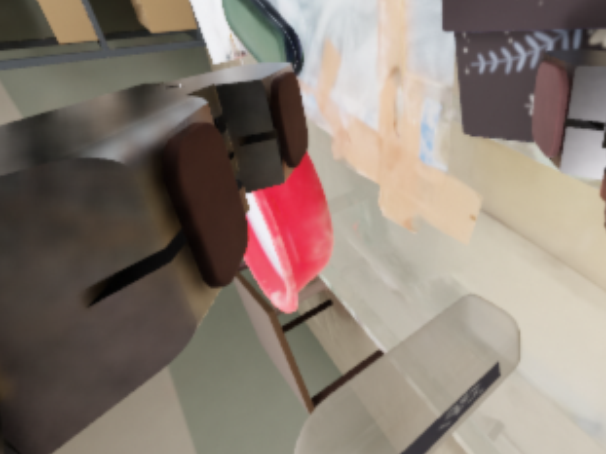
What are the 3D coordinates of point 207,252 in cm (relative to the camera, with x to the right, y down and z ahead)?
(-1.4, 0.4, 7.2)

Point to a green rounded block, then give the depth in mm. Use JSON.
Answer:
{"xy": [250, 24], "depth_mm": 509}

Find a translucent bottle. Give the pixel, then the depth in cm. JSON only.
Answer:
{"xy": [458, 378], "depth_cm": 26.8}

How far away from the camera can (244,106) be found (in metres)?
0.111

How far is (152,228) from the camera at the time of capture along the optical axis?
0.063 m

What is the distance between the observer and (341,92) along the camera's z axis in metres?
0.421

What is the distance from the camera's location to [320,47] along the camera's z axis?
0.426m

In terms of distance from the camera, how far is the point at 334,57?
40.6 centimetres

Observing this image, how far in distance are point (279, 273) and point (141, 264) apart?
2.455ft

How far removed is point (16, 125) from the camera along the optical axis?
7.6 centimetres

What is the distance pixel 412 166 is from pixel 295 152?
0.830ft

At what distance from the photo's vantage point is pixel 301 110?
0.456ft

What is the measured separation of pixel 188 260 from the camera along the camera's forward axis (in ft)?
0.233

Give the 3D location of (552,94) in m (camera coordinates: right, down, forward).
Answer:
(0.079, -0.042, 0.092)

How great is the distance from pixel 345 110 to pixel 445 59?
0.185m
